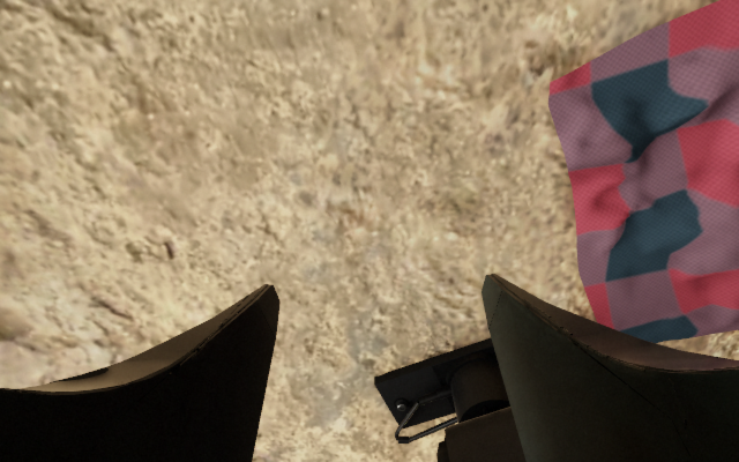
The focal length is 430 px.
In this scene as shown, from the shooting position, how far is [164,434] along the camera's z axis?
0.08m

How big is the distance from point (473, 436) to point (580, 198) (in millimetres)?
217

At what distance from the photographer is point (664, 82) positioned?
0.33 meters

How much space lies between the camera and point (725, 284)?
1.315ft

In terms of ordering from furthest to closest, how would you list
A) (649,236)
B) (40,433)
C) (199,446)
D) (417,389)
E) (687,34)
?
(417,389)
(649,236)
(687,34)
(199,446)
(40,433)

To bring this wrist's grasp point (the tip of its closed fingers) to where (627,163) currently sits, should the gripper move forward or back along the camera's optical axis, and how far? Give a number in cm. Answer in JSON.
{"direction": "forward", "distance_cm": 20.4}

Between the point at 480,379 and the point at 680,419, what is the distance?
37.5 centimetres

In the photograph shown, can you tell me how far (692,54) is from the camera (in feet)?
1.06

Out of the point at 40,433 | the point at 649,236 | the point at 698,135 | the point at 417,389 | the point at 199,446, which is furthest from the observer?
the point at 417,389

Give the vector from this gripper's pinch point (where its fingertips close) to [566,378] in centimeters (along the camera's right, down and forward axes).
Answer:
(3.8, 1.5, -5.6)

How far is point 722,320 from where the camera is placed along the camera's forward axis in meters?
0.42

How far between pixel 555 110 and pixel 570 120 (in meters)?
0.01

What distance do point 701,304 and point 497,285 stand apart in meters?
0.41

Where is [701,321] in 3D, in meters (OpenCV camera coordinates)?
(0.326, 0.089, 0.421)

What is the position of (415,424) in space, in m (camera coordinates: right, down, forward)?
(0.051, 0.216, 0.478)

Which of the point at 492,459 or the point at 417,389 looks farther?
the point at 417,389

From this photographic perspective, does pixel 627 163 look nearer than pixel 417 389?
Yes

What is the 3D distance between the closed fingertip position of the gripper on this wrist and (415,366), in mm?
335

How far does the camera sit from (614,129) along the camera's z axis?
13.29 inches

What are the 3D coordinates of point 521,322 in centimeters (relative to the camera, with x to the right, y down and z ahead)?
(4.0, 2.4, 11.2)

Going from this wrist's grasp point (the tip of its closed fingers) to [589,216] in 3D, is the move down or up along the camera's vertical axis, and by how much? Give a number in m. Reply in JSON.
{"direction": "up", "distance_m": 0.028}

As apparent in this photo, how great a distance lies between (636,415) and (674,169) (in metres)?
0.38

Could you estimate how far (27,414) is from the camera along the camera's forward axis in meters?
0.05

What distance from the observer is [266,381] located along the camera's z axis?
136 mm

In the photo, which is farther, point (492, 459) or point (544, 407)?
point (492, 459)

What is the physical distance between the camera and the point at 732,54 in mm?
313

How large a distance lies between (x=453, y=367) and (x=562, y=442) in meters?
0.36
